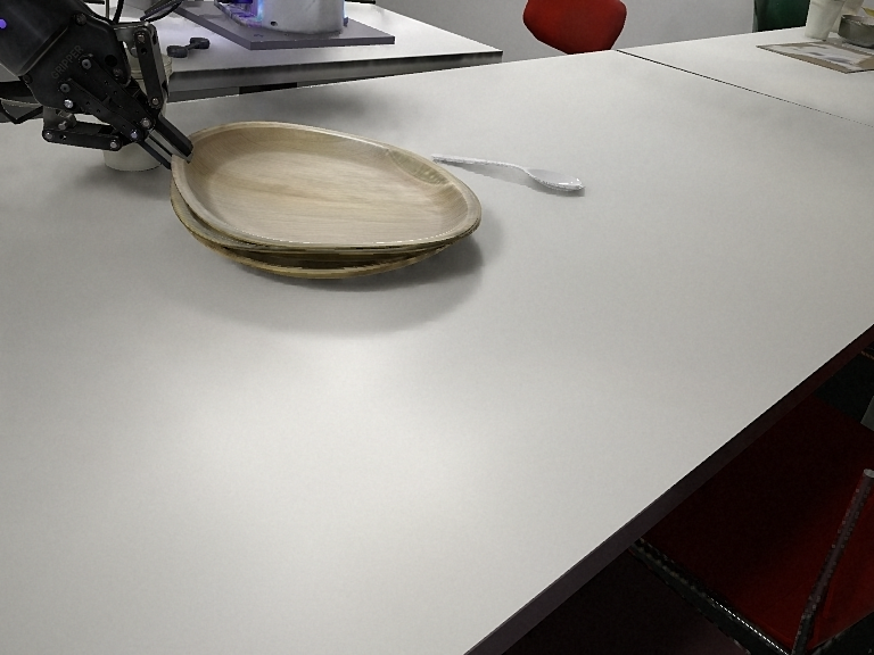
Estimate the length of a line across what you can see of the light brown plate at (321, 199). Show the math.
True size: about 25.4 cm
Edge pixels: (171, 174), (477, 204)
Size in pixels = sqrt((477 - 171)^2 + (204 - 174)^2) = 307 px
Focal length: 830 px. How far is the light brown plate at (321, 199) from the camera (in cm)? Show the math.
Distance = focal length * true size / size in pixels = 830 * 25.4 / 307 = 68.7 cm
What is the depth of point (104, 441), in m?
0.451
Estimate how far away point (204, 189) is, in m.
0.664
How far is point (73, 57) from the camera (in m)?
0.615
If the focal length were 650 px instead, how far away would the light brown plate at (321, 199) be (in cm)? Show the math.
Distance = focal length * true size / size in pixels = 650 * 25.4 / 307 = 53.8 cm
